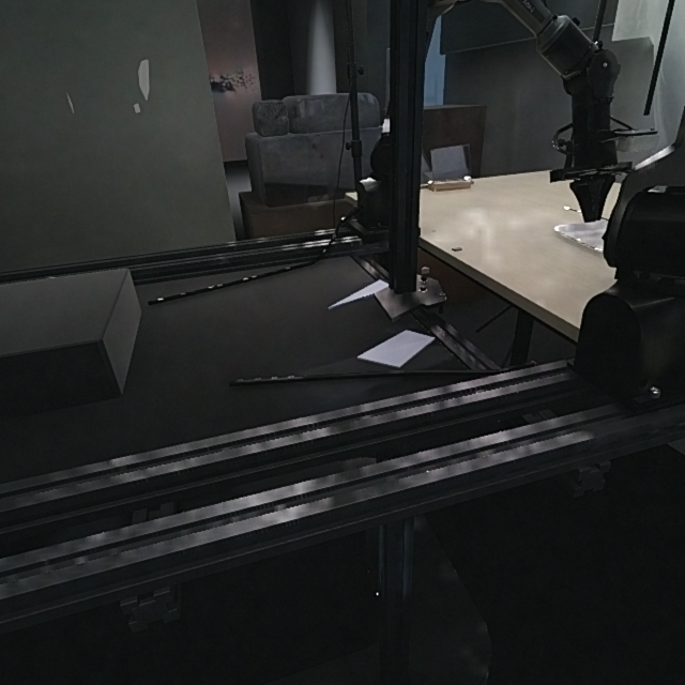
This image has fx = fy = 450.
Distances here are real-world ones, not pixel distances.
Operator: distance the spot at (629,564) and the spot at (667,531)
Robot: My estimate is 6.5 inches.
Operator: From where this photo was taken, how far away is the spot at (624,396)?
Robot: The spot at (624,396) sits about 14.3 inches away.
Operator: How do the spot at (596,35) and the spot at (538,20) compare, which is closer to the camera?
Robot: The spot at (538,20) sits closer.
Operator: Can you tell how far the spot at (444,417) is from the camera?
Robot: Approximately 15.6 inches.
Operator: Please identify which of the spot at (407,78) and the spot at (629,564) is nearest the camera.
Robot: The spot at (407,78) is closer.
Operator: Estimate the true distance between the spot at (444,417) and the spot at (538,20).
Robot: 26.3 inches
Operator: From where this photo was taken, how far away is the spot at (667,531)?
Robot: The depth is 44.5 inches.
